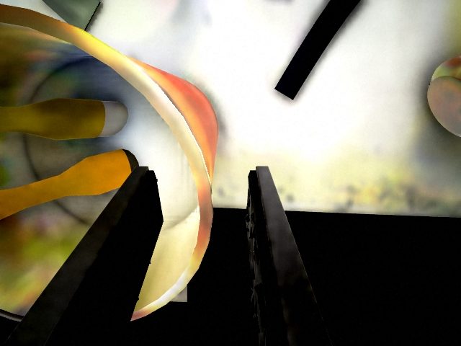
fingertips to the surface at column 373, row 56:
18.2 cm
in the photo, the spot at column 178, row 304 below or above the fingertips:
below
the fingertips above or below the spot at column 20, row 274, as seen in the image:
above
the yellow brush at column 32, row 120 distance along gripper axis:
2.2 cm
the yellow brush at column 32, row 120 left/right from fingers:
6.6 cm to the left
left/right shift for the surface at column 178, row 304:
5.0 cm to the left
